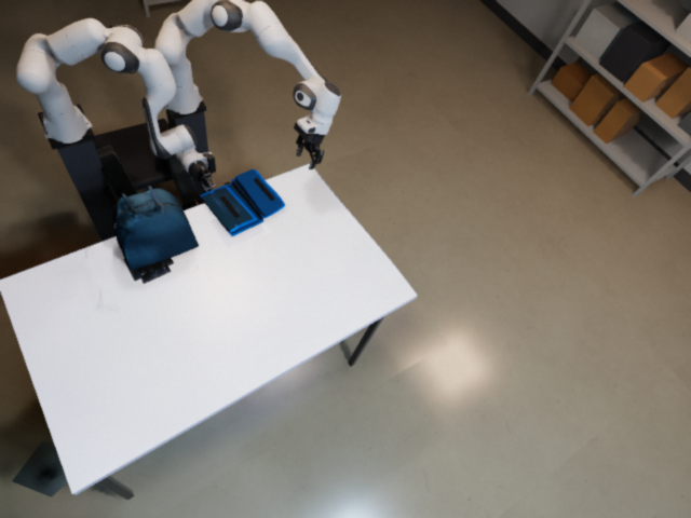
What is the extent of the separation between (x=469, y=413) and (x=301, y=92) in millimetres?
1785

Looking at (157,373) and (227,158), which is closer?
(157,373)

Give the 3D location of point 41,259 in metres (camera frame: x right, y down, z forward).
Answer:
(-1.612, 0.003, 2.459)

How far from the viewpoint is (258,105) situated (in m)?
3.340

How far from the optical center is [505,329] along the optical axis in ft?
8.935

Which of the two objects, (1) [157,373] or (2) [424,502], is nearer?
(1) [157,373]

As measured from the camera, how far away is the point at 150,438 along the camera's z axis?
143.9 centimetres

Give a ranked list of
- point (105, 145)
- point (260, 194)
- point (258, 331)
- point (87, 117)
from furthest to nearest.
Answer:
point (87, 117) → point (105, 145) → point (260, 194) → point (258, 331)

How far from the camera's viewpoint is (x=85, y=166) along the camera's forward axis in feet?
6.831

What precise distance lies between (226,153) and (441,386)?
6.484 feet

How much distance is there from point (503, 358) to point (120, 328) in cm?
198.6

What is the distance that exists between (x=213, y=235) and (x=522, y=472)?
6.168 ft

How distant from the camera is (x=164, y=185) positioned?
284.1cm

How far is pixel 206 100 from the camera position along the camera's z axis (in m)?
3.274

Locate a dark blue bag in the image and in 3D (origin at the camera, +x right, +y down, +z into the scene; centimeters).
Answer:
(143, 235), at (-69.1, -7.9, 158.4)

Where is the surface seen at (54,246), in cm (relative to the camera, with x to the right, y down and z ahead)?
(-157.5, -6.7, 251.0)

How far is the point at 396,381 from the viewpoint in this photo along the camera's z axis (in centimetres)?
244.6

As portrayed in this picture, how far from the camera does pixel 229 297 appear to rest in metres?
1.729
